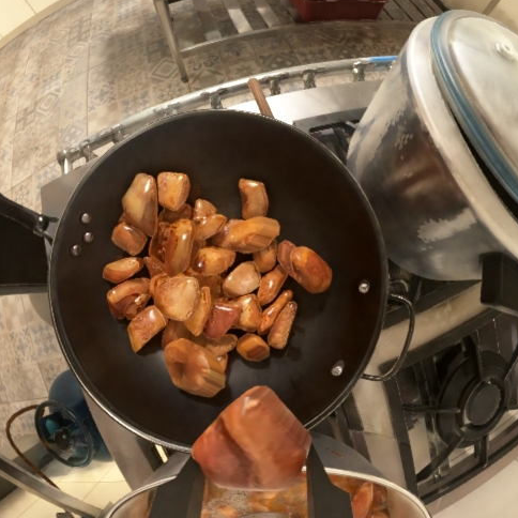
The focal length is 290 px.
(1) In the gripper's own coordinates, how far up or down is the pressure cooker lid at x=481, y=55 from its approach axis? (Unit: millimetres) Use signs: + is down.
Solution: -211
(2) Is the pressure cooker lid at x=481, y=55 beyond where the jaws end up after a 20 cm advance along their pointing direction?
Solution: No
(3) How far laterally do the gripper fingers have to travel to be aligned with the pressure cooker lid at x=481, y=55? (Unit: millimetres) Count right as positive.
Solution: 159
